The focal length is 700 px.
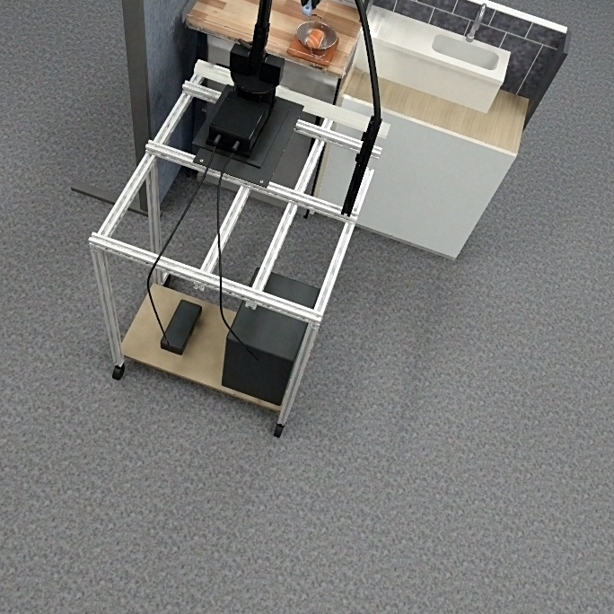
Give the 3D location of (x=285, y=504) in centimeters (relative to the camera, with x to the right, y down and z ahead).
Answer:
(-5.2, 48.8, 171.9)

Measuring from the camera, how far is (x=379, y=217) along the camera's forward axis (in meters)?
2.101

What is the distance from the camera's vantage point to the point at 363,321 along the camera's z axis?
201.7 cm

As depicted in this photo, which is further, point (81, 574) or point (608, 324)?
point (608, 324)

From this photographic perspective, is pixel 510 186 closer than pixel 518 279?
No

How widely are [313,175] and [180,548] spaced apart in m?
1.049

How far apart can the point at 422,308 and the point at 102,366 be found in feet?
3.020

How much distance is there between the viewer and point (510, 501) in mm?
1811

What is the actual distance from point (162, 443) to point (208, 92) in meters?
0.854

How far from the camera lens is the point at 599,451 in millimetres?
1921

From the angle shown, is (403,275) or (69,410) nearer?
(69,410)

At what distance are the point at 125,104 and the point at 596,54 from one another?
1856 millimetres

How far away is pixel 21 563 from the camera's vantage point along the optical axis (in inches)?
61.64

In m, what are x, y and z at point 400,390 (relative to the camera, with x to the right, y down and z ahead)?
(0.258, 0.229, 1.925)

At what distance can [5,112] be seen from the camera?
2205mm

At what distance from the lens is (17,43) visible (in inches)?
92.93

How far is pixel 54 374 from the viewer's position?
1798 millimetres
